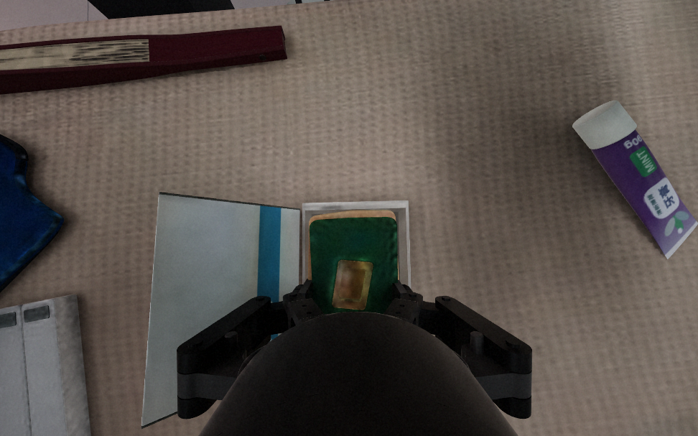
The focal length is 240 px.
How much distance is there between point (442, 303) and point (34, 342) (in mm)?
346

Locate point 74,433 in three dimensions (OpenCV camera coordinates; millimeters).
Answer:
(-242, 189, 214)

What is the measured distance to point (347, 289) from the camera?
18.4 centimetres

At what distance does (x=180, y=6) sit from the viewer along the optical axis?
36.1 centimetres

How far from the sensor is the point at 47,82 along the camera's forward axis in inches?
9.45

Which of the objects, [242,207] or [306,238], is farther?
[306,238]

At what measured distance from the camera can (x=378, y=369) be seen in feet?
0.137

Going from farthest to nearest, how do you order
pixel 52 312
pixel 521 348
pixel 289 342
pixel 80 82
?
1. pixel 80 82
2. pixel 52 312
3. pixel 521 348
4. pixel 289 342

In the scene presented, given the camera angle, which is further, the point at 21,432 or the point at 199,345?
the point at 21,432

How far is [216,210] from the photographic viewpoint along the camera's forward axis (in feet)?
0.509

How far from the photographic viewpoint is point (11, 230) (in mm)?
219

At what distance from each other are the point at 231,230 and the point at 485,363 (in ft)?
0.513

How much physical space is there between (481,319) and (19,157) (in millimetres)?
413

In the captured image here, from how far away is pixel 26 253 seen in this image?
224mm

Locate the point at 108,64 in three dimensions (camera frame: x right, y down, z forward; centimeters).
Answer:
(-23.4, -14.9, 23.1)

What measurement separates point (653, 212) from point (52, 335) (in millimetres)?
561

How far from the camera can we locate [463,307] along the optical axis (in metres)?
0.129
